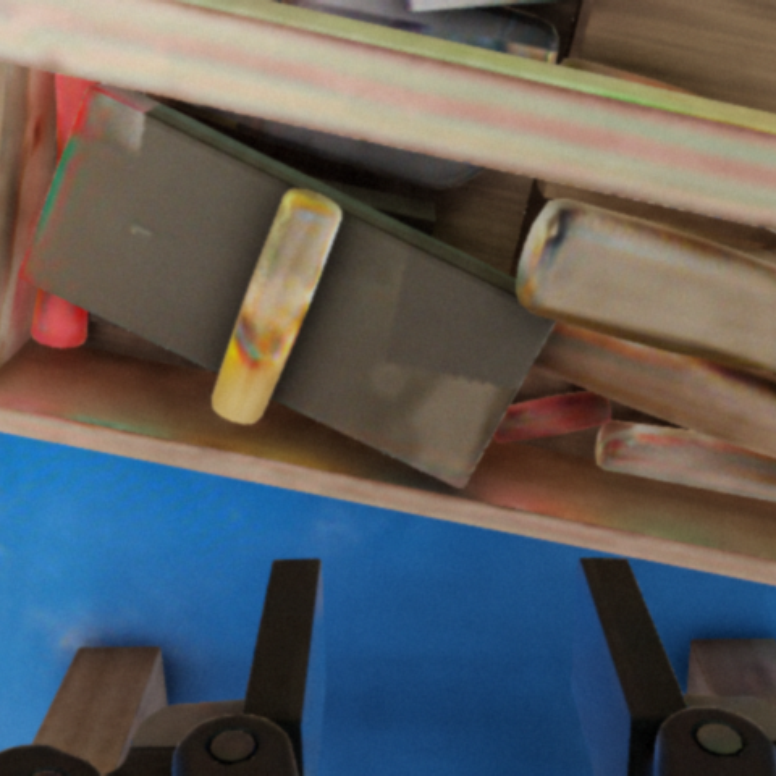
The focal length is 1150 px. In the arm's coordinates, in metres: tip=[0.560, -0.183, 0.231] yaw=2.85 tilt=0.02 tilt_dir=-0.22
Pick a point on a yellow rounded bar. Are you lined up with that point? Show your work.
Yellow rounded bar: pixel (307, 246)
Spot straight below the gripper: (435, 278)
Offset right in the picture ≈ -0.036 m
Offset up in the picture ≈ 0.012 m
Picture right, in the arm's axes = (cos(yaw), sin(yaw)) = (cos(2.85), sin(2.85)) = (-0.958, 0.287)
Picture up, in the arm's axes = (-sin(yaw), cos(yaw)) = (-0.287, -0.958)
Move = offset right · picture right + offset up · picture up = -0.036 · (-0.958, 0.287) + 0.012 · (-0.287, -0.958) = (0.031, -0.022) m
Target = tip + move = (0.560, -0.183) + (0.031, -0.022) = (0.591, -0.205) m
Length of the move = √(0.031² + (-0.022)²) = 0.038 m
Lined up (within 0.02 m)? 0.038 ≥ 0.02, so no
